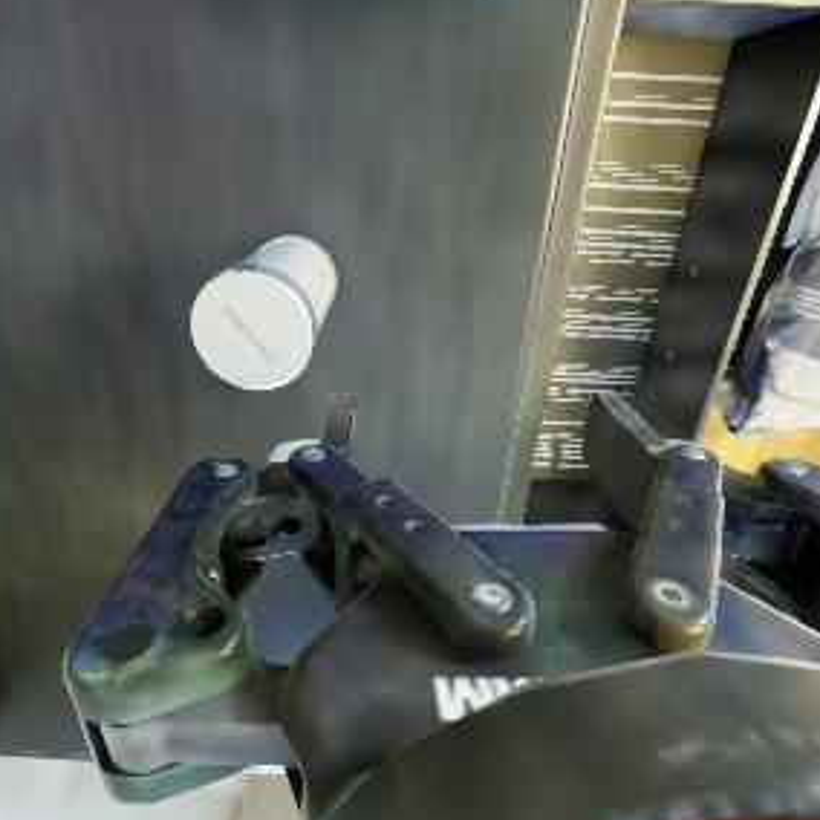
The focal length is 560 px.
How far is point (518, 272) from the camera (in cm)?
27.6
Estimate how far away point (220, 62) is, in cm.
23.9
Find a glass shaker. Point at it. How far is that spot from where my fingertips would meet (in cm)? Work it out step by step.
Where the fingertips would meet: pixel (467, 413), depth ≈ 17.6 cm
Glass shaker: pixel (293, 255), depth ≈ 22.9 cm
Forward = object depth − fingertip depth = 22.9 − 17.6 = 5.3 cm
Right of the fingertips ≈ -6.3 cm
Down from the fingertips ≈ -6.8 cm
Distance = √(forward² + right² + down²) = √(5.3² + (-6.3)² + (-6.8)²) = 10.7 cm
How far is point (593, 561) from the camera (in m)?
0.094
